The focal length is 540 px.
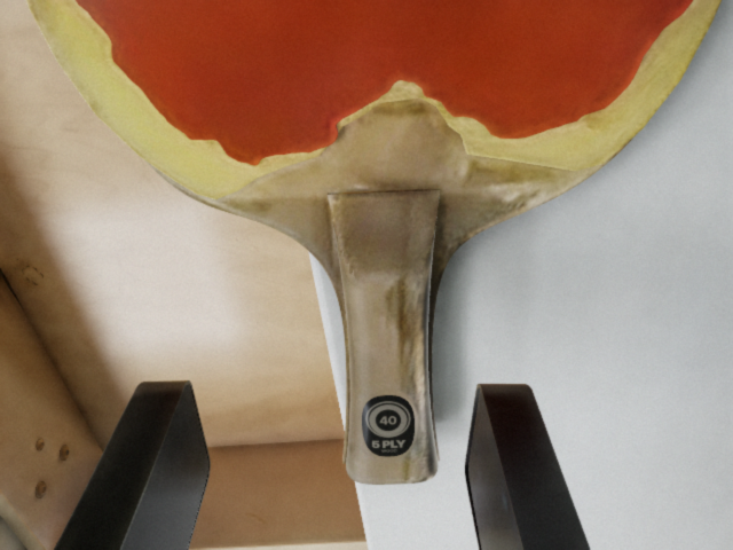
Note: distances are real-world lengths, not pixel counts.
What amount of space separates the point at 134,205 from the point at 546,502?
0.325 metres

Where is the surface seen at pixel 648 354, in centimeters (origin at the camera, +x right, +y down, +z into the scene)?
(9.4, 2.6, 17.9)

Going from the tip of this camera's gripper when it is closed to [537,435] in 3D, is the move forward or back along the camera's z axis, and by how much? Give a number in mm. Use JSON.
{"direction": "back", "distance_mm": 17}

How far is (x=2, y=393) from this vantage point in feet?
1.167

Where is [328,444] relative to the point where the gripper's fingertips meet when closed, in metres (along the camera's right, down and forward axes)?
(-0.027, 0.116, 0.356)

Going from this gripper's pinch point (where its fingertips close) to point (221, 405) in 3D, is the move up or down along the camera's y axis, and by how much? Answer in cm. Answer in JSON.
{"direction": "down", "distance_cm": 8.0}

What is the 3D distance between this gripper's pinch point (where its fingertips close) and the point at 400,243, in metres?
0.060

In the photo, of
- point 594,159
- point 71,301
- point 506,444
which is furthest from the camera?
point 71,301

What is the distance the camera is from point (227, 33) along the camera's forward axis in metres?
0.116

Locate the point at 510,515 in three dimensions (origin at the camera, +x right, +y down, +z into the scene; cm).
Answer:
(1.7, 2.9, 6.5)

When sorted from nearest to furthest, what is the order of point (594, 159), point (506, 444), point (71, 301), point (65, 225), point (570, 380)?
point (506, 444) → point (594, 159) → point (570, 380) → point (65, 225) → point (71, 301)

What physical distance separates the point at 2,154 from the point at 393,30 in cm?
30.0

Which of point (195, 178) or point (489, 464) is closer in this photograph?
point (489, 464)

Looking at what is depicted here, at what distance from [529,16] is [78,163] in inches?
11.47

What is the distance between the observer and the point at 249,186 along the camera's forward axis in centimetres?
13.6

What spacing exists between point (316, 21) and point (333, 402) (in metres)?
0.347

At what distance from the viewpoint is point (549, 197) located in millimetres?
138

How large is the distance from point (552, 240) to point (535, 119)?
1.72 inches

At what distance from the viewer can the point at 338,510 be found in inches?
15.42

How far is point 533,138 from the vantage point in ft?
0.421

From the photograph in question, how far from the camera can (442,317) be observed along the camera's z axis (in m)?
0.173

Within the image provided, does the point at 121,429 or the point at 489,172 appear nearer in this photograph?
the point at 121,429

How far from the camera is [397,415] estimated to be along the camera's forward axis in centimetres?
16.3

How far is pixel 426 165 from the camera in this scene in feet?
0.438

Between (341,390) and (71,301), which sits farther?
(71,301)

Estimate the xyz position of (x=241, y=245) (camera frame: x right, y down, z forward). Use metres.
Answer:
(-0.081, -0.019, 0.349)

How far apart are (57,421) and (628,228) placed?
416 mm
